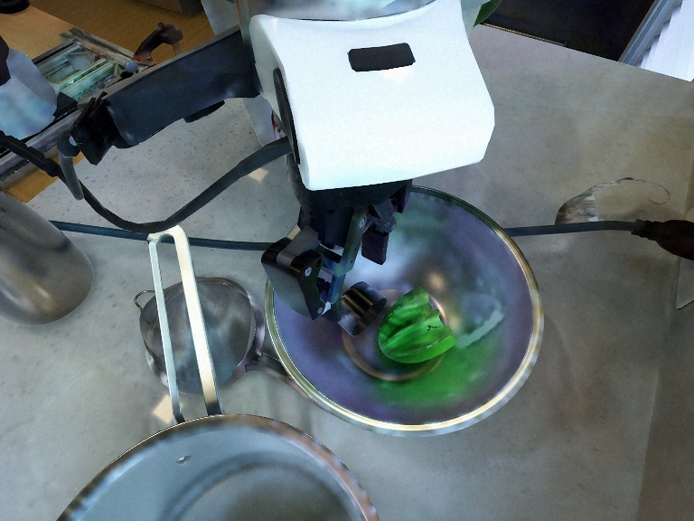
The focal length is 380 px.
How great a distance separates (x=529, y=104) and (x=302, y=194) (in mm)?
431

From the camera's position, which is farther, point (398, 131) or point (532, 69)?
point (532, 69)

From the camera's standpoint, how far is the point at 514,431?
300 millimetres

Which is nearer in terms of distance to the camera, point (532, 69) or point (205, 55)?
point (205, 55)

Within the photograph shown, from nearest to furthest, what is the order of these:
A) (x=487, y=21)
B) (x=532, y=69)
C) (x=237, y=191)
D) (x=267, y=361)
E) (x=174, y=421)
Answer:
(x=174, y=421)
(x=267, y=361)
(x=237, y=191)
(x=532, y=69)
(x=487, y=21)

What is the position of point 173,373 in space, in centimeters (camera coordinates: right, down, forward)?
(-10.2, 6.6, 22.6)

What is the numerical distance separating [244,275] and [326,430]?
162 mm

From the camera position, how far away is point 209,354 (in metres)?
0.231

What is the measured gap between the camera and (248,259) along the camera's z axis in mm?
384

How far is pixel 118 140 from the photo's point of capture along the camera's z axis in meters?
0.179

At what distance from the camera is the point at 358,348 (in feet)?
1.095

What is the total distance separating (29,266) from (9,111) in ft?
1.705

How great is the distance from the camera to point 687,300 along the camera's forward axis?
323 millimetres

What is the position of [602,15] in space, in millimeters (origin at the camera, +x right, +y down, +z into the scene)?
(940, -900, 1415)

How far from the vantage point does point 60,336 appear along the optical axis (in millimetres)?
344

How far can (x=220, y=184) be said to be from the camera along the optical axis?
178 mm

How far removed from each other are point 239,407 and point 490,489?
0.200m

